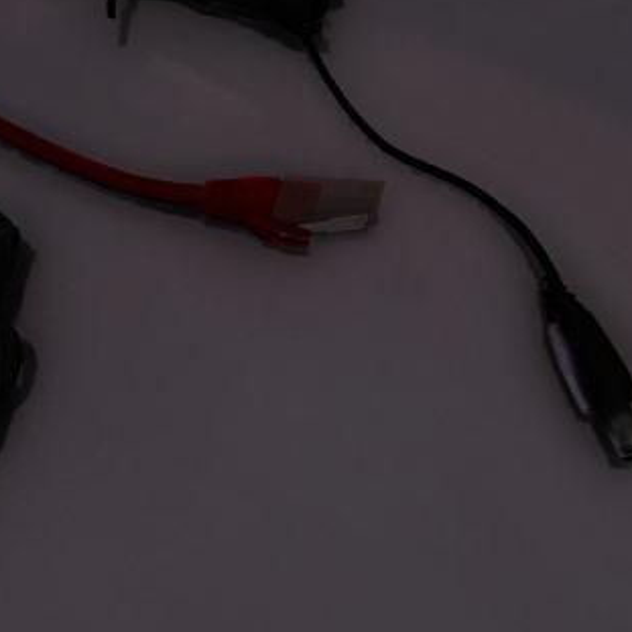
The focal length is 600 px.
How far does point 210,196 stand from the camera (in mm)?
142

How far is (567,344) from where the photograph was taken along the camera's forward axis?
13.8cm

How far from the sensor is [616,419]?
0.133 m

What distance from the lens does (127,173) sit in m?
0.149

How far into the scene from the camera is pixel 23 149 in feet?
0.496

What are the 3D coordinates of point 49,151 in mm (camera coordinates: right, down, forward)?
(-72, -44, 149)

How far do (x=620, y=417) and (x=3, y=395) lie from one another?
5.09 inches

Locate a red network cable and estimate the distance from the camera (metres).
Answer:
[120,181], 0.147 metres

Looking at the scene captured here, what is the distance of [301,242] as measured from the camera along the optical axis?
146 millimetres

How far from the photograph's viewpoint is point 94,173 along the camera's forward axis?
0.148m

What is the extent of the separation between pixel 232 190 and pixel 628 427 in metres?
0.095

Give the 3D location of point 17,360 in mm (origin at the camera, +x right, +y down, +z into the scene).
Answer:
(-69, 10, 129)

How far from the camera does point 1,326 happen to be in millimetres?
130

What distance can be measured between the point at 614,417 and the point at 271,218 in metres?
0.081
